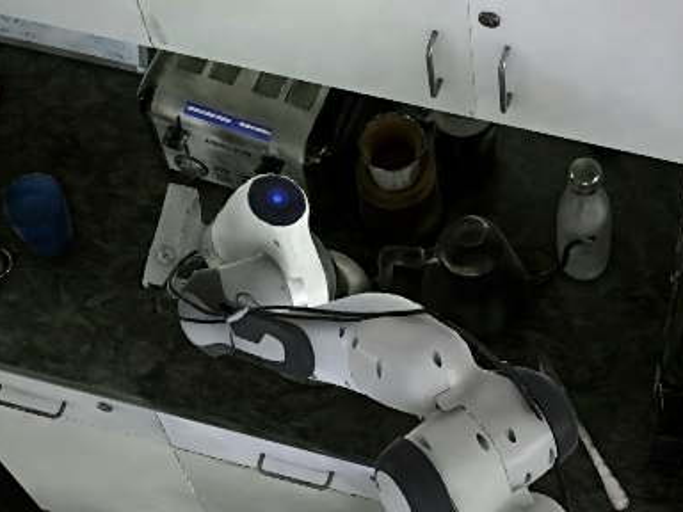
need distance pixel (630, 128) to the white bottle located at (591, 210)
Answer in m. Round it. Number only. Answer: 0.3
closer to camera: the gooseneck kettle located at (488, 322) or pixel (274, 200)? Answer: pixel (274, 200)
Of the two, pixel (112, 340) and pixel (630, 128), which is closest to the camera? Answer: pixel (630, 128)
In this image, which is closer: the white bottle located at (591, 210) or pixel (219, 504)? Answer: white bottle located at (591, 210)
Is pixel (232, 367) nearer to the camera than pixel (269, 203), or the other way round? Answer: pixel (269, 203)
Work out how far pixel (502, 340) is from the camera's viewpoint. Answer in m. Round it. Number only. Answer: 2.8
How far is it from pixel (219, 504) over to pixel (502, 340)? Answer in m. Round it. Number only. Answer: 0.6
